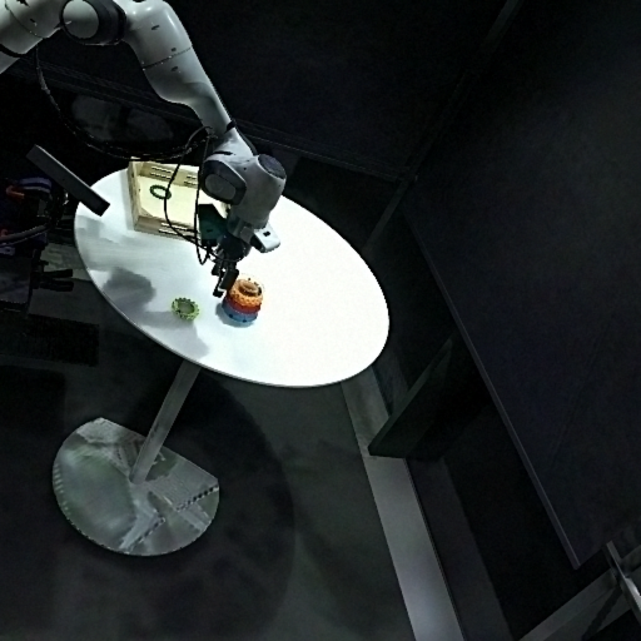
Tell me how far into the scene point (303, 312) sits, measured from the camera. 2.02 m
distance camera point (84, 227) 1.89 m
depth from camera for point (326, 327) 2.02 m
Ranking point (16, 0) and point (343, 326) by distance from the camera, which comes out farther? point (343, 326)
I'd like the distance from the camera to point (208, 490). 2.78 m
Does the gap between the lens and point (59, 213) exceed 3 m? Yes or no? no
